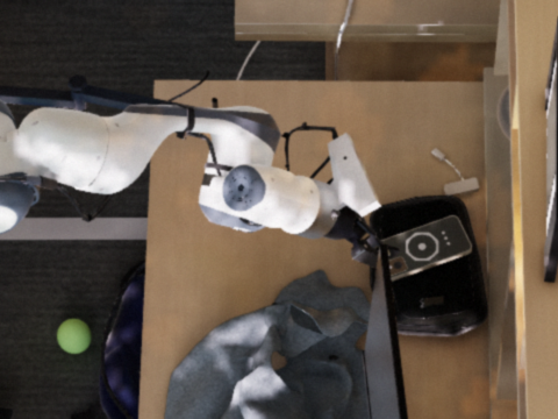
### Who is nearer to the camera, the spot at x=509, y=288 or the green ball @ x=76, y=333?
the spot at x=509, y=288

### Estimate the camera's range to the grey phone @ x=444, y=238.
453 centimeters

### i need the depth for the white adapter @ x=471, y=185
467 centimeters

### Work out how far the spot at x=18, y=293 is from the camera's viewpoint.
542 centimeters

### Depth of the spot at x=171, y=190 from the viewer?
468 centimeters

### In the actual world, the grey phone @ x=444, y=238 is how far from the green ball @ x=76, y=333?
102 centimeters

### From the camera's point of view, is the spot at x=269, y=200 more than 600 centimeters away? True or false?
false

